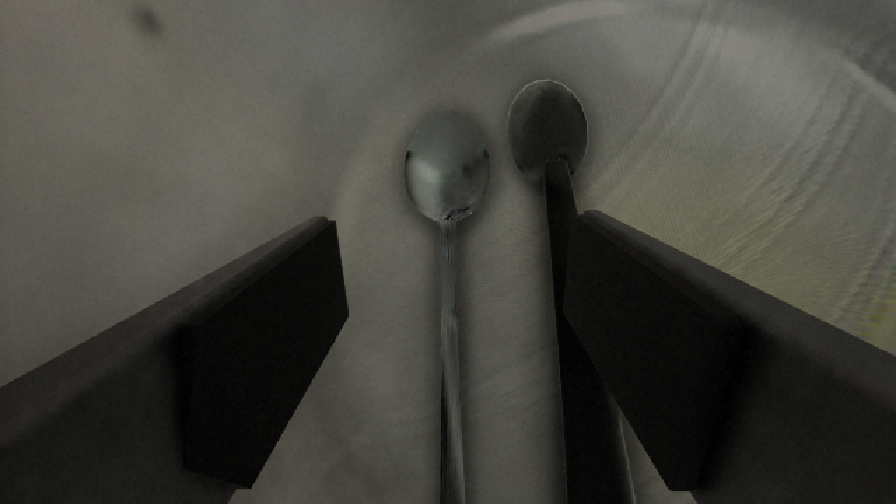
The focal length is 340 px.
1. Hey, is the hand aimed at the small metal spoon located at <461, 182> to within about 1.2 inches?
Yes.
2. Are the gripper and point <457, 88> aligned to within 1.4 inches?
No.
3. Give me the fingertip distance to point <829, 2>. Measure in inches. Digits only.
8.8
4. How far past the fingertips, in the pointing direction, is the small metal spoon located at <461, 182>? Measure in inches. Digits only.
2.4
5. What is the projected distance from the fingertips to point <457, 88> along the approach direction? Measure in inches. Digits only.
3.6
6. left or right of the gripper, point <686, 184>?
right
7. Would the gripper still be short of point <686, 184> after advancing 3.5 inches in the direction it points?
No.
